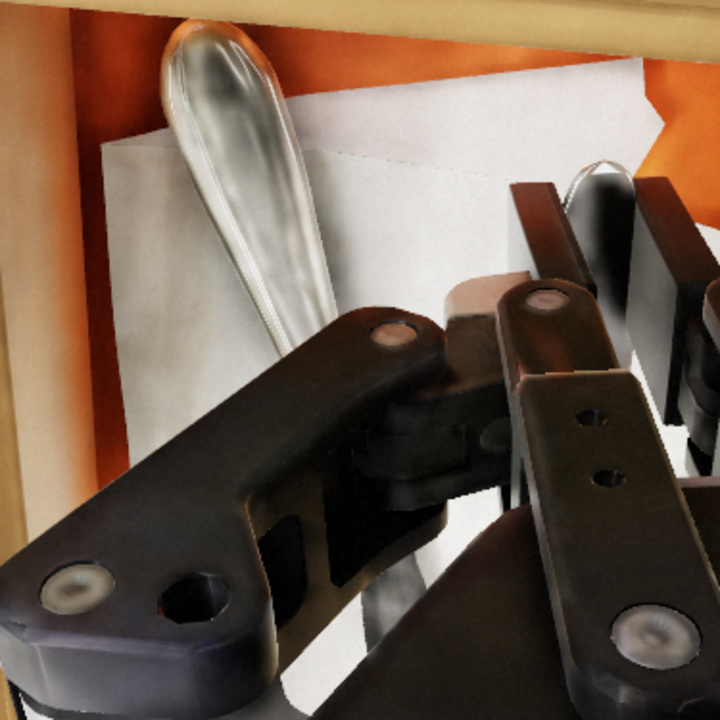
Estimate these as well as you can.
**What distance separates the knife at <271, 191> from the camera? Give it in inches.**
7.5

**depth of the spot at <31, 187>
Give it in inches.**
6.6

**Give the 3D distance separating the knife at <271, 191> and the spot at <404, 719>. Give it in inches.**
5.0

